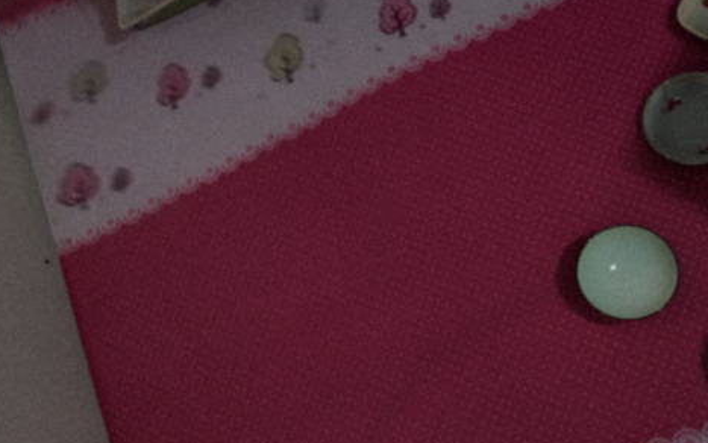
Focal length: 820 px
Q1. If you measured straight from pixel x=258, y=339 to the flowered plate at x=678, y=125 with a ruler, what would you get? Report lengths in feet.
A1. Estimated: 2.3 feet.

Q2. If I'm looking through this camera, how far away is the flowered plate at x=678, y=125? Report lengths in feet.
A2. Its depth is about 3.9 feet.

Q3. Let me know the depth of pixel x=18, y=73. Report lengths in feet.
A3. That's 5.2 feet.

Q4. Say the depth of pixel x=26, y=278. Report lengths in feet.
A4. That's 4.3 feet.

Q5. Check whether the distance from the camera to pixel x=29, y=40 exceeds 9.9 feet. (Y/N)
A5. N

